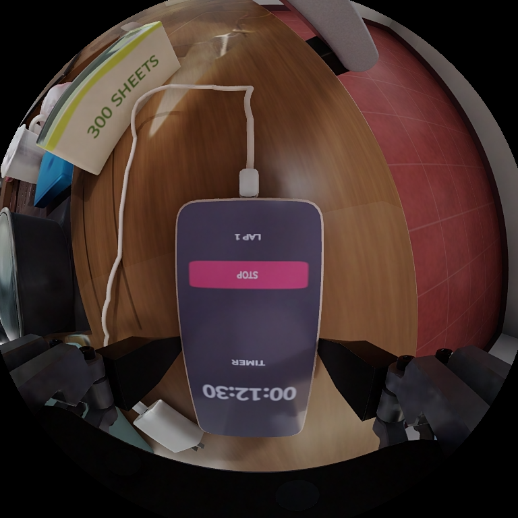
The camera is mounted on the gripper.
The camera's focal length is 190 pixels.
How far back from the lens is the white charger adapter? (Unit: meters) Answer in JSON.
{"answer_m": 0.111}
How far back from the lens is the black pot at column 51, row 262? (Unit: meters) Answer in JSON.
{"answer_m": 0.112}
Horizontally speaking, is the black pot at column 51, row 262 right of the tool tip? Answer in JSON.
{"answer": false}
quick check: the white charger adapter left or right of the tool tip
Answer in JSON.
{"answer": "left"}
